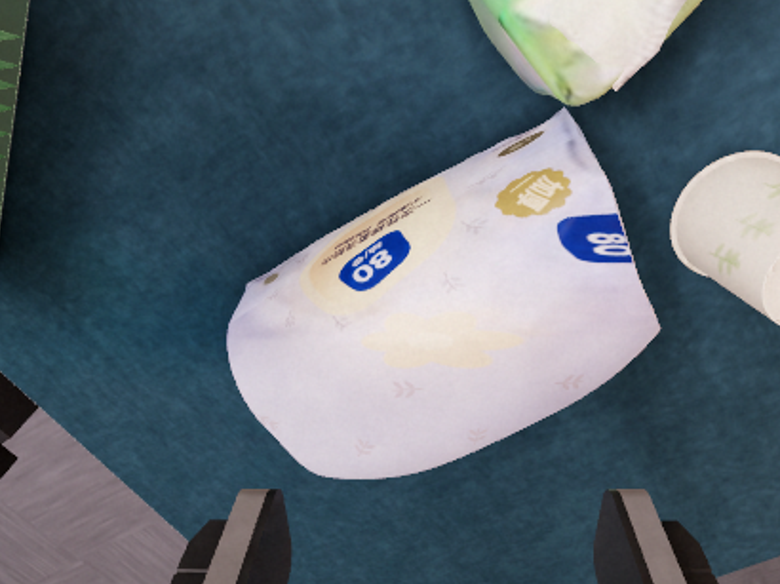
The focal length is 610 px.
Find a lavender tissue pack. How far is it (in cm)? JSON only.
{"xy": [379, 358], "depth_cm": 26.7}
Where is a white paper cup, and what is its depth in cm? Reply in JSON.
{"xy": [723, 206], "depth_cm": 30.8}
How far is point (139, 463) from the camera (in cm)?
43.1
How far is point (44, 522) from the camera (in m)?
1.52
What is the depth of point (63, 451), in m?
1.41
